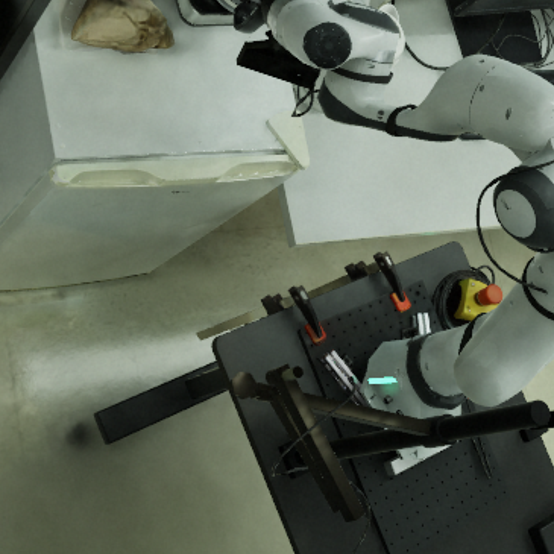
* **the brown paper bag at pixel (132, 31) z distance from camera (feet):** 6
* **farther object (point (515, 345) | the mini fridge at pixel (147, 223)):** mini fridge at pixel (147, 223)
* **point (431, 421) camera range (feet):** 5
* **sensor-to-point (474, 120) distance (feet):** 5
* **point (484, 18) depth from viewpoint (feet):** 8
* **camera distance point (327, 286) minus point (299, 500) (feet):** 1
